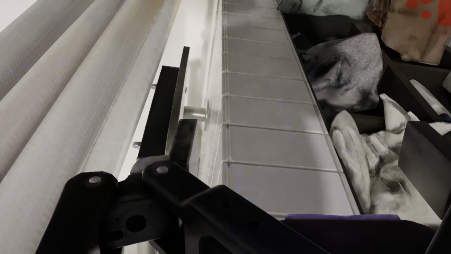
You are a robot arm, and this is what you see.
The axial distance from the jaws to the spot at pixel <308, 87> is 41.3 centimetres.
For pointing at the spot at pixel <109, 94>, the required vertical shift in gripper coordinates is down.
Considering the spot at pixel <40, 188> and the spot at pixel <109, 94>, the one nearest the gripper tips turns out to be the spot at pixel <40, 188>.
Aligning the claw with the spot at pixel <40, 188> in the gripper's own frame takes 20.0 centimetres to the left and 12.5 centimetres down.
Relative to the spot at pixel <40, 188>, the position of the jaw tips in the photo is higher.
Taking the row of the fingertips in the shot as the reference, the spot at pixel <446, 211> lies below it.
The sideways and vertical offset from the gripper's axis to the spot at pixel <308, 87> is 9.9 centimetres to the right and 12.5 centimetres down.
